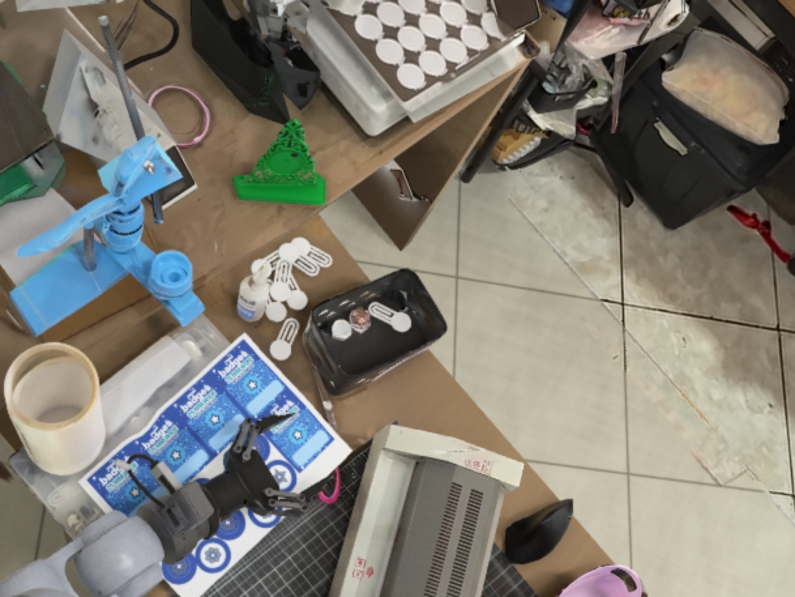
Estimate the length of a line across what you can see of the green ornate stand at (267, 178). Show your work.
Physical size ≈ 12.9 cm
Edge pixels: (236, 193), (313, 159)
Apparent size = √((313 - 236)² + (193 - 159)²) = 84 px
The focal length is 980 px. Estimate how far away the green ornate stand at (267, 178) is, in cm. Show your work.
Depth = focal length × physical size / apparent size = 980 × 12.9 / 84 = 150.5 cm
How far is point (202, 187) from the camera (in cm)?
144.3
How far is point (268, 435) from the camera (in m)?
1.299
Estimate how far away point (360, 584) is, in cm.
125.3
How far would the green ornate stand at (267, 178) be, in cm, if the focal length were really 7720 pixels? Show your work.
Depth = focal length × physical size / apparent size = 7720 × 12.9 / 84 = 1185.6 cm
